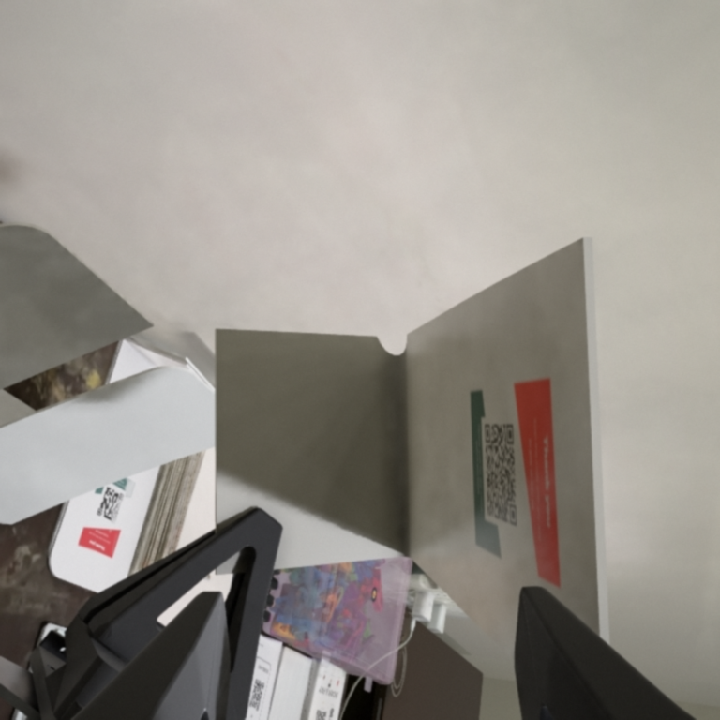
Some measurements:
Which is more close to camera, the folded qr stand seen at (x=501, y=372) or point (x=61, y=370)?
Pretty sure it's the folded qr stand seen at (x=501, y=372).
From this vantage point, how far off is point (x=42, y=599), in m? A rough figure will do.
I'd estimate 0.60 metres.
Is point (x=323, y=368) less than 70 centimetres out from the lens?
Yes
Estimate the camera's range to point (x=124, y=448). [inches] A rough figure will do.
Point (x=124, y=448) sits about 20 inches away.
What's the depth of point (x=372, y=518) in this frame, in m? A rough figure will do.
0.35 metres.
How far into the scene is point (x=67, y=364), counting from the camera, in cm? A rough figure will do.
The depth is 63 centimetres.
